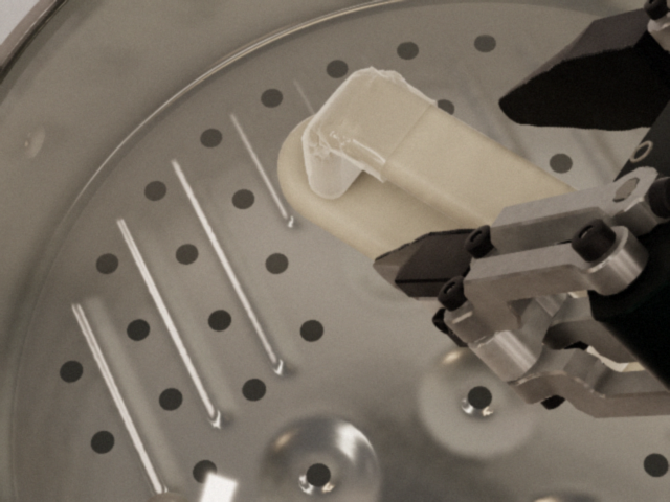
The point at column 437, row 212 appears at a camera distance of 41.8 cm.
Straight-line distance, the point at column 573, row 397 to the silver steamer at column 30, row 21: 22.7 cm.
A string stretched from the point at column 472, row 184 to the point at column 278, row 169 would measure 6.4 cm.
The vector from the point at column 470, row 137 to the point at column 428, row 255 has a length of 5.3 cm.
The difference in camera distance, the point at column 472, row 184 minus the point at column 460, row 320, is 7.4 cm.
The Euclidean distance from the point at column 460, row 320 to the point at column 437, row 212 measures 11.2 cm.
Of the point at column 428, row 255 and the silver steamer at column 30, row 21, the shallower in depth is the point at column 428, row 255.
